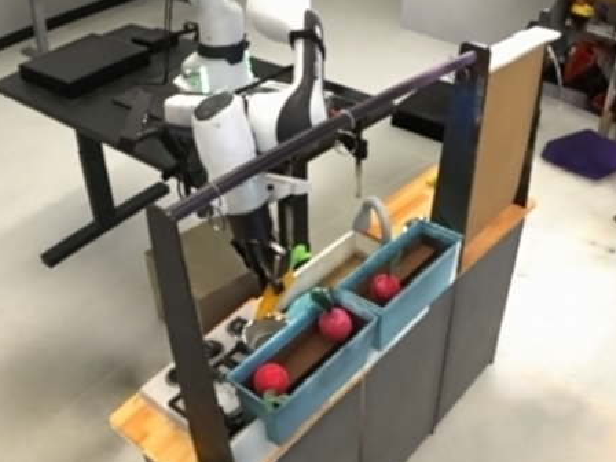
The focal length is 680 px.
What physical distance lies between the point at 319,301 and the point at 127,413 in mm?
408

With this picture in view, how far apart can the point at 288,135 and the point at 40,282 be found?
1.652 m

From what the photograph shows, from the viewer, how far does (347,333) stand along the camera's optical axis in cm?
109.8

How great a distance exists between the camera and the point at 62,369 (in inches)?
79.42

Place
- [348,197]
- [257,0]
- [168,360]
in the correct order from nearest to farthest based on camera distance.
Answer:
[257,0] < [168,360] < [348,197]

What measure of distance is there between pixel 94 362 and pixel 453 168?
130.9 cm

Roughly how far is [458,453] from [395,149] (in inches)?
65.03

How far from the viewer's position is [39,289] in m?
2.336

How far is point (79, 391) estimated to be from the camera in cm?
194.2

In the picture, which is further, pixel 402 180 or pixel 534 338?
pixel 402 180

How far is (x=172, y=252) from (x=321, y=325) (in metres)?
0.398

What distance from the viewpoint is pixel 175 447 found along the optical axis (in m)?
1.090

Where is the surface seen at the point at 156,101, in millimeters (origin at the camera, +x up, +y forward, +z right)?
(361, 1830, -421)

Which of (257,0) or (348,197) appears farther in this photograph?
(348,197)

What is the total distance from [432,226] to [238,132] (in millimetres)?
462

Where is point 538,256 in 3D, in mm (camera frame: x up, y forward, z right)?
(-83, 2402, 844)

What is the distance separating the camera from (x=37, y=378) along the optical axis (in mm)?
1988

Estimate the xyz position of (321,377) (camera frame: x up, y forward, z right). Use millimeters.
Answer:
(-224, 1029, 18)

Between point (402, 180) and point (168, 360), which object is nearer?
point (168, 360)

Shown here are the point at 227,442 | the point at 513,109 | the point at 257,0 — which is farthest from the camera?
the point at 513,109

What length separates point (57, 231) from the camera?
8.592 feet

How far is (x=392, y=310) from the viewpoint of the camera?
3.761 feet

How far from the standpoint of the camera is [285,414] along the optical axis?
38.79 inches
